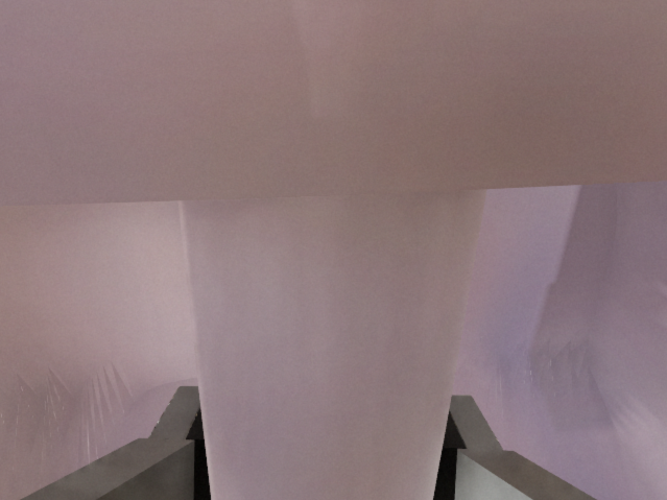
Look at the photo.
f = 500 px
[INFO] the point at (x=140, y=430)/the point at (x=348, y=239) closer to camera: the point at (x=348, y=239)
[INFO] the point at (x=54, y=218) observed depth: 80 mm
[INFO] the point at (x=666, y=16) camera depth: 33 mm
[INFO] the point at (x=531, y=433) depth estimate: 107 mm
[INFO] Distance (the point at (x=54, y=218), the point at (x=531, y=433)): 97 mm
